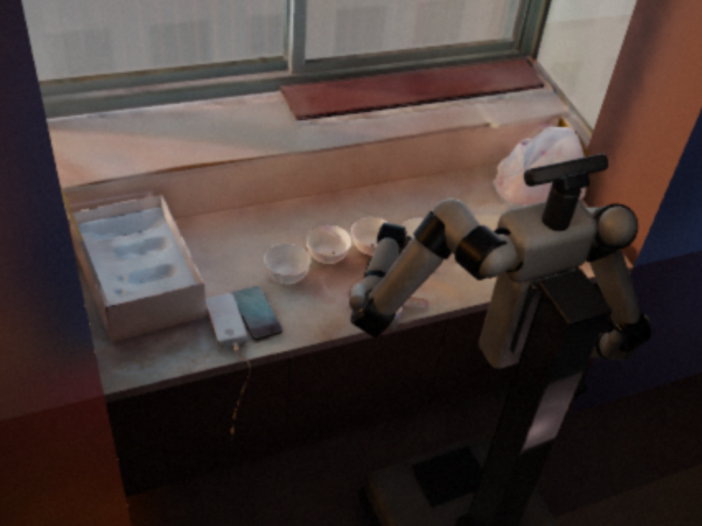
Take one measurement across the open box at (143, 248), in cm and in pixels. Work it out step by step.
Physical size ≈ 24.3 cm
Opposite edges: (84, 272), (180, 234)
Size in pixels = √((180 - 84)² + (272 - 234)²) = 103 px
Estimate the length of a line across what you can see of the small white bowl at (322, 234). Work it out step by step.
Physical size ≈ 11.8 cm
Opposite edges: (306, 244), (351, 244)
Size in pixels = 351 - 306 = 45 px
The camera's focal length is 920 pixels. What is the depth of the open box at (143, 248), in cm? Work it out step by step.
Distance = focal length × physical size / size in pixels = 920 × 24.3 / 103 = 217.0 cm
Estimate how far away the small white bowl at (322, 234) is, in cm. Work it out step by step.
Distance = focal length × physical size / size in pixels = 920 × 11.8 / 45 = 241.2 cm
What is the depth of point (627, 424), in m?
3.262
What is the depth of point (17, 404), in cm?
198.3
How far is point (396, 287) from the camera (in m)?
1.892
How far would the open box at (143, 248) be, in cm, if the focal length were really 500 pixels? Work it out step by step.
Distance = focal length × physical size / size in pixels = 500 × 24.3 / 103 = 118.0 cm
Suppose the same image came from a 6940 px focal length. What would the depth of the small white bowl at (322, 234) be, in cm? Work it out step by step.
Distance = focal length × physical size / size in pixels = 6940 × 11.8 / 45 = 1819.8 cm
